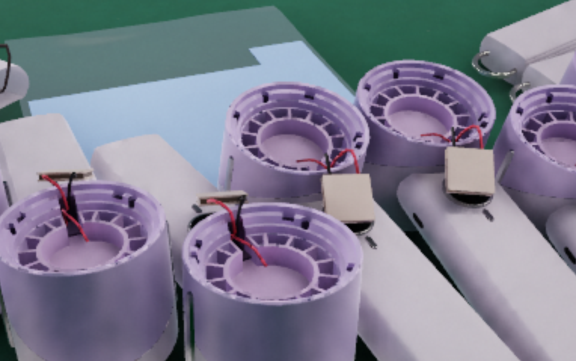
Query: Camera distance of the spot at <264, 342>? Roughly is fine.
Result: About 24 cm.
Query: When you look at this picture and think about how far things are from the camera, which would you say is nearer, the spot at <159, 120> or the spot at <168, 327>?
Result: Should be the spot at <168, 327>.
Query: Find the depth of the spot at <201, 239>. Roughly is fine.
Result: Its depth is about 27 cm.
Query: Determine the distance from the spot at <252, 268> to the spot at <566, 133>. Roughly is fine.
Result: Approximately 17 cm.
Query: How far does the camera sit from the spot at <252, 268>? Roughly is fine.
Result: That's 28 cm.
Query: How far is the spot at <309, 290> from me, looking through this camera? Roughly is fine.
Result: Its depth is about 25 cm.
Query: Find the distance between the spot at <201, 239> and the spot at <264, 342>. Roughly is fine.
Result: They're about 5 cm apart.
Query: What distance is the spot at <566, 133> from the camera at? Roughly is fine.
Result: It's roughly 36 cm from the lens.
